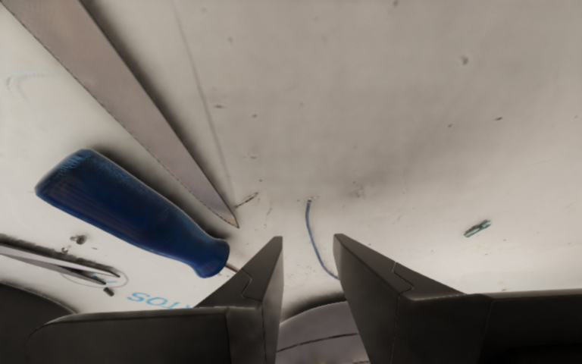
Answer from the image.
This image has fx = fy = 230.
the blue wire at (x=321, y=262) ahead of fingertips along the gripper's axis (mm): 45
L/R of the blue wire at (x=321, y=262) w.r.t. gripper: right
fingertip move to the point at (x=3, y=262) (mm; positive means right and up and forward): -192, -31, +40
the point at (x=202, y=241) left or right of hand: left
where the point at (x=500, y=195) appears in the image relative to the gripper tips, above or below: above
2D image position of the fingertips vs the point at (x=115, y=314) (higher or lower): higher
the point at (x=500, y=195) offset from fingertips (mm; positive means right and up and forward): +106, +18, +17
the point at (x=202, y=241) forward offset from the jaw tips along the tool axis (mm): 12
